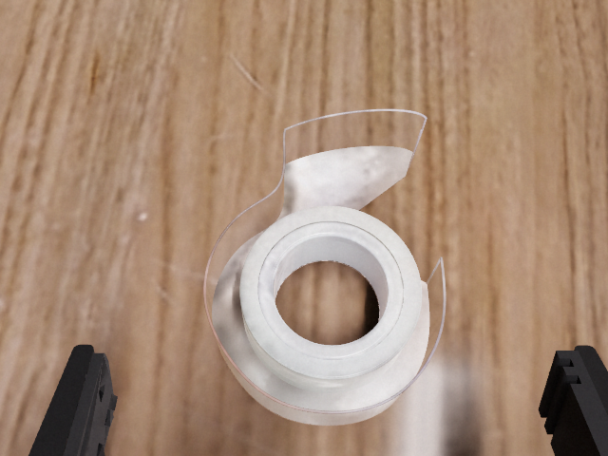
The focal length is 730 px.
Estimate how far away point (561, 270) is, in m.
0.200
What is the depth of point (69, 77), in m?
0.225
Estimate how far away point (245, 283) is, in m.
0.178
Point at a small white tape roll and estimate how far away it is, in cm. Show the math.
Location: (334, 161)
Edge pixels: (305, 120), (339, 425)
Apparent span = sqrt((339 - 305)^2 + (425 - 120)^2) = 307 px
Real span ≈ 8.1 cm
Distance = focal length * real span / apparent span = 730 * 8.1 / 307 = 19.3 cm
